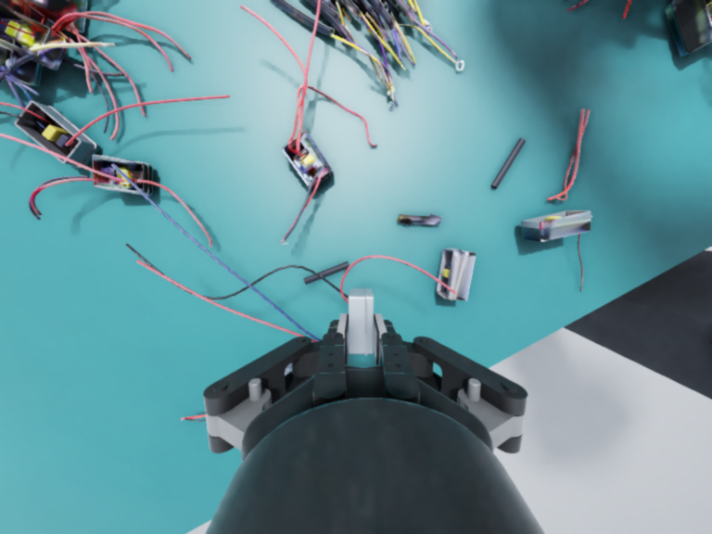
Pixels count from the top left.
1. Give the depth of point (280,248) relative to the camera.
Roughly 242 mm
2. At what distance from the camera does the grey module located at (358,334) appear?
Roughly 175 mm
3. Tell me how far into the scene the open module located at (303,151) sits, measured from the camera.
Roughly 211 mm
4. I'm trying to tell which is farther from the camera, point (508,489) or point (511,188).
Point (511,188)
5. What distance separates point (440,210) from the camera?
Roughly 239 mm
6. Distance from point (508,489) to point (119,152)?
Roughly 338 mm
